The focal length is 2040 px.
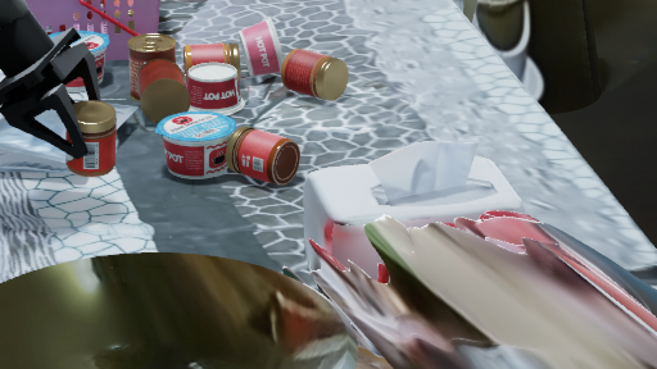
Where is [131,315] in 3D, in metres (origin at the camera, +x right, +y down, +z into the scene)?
(-0.170, 0.114, 1.765)

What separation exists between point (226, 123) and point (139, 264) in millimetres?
359

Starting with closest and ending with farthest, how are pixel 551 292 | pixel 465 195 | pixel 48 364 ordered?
1. pixel 551 292
2. pixel 48 364
3. pixel 465 195

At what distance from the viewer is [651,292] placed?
1.669 m

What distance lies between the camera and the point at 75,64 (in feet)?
6.478

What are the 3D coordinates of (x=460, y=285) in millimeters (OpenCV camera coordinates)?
(106, 81, 1641)

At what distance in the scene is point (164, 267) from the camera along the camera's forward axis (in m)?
1.780

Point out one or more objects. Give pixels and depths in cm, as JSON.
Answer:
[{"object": "red jar", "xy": [250, 162], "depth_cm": 206.6}, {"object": "pink cup", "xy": [257, 39], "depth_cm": 232.9}, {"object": "blue lidded red cup", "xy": [182, 136], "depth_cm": 207.6}]

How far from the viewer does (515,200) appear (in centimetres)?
181.9

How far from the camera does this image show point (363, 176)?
1863 millimetres

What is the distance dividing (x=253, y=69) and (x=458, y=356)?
791 mm

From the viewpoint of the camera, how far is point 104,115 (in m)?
1.982

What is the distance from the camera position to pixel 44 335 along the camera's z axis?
1.732 m

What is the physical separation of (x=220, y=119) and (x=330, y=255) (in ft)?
1.321

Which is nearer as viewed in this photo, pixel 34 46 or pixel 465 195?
pixel 465 195

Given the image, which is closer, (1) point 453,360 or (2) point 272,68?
(1) point 453,360

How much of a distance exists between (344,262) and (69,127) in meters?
0.336

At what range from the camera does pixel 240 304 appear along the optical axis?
5.751 feet
